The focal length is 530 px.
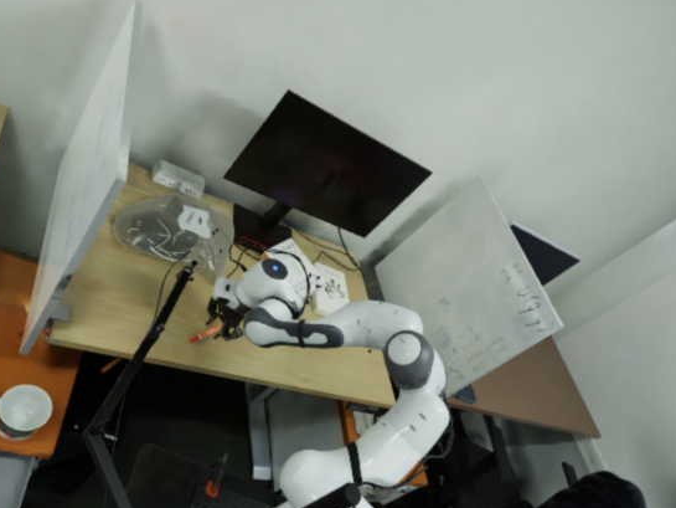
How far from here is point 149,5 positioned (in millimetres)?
1507

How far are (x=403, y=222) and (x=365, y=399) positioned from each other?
0.876 m

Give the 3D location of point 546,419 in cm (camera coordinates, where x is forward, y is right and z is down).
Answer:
(241.0, 93.3, 74.5)

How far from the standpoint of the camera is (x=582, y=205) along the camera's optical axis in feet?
8.326

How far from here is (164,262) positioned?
1629 mm

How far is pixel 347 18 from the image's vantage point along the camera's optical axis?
164.3 centimetres

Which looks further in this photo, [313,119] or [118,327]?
[313,119]

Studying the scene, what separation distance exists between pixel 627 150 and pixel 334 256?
132.0 centimetres

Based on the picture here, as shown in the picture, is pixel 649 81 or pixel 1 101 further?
pixel 649 81

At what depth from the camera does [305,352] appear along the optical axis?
1791 mm

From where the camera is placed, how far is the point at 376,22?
167.2cm

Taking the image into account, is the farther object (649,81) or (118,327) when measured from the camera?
(649,81)

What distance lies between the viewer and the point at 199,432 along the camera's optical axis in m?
2.283

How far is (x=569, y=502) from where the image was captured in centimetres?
199.9

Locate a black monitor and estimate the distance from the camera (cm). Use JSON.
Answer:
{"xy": [306, 176], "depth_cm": 176.9}

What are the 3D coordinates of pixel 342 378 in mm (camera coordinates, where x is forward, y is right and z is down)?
(1831, 15, 430)

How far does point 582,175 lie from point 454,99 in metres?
0.810

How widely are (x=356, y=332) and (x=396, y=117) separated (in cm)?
102.6
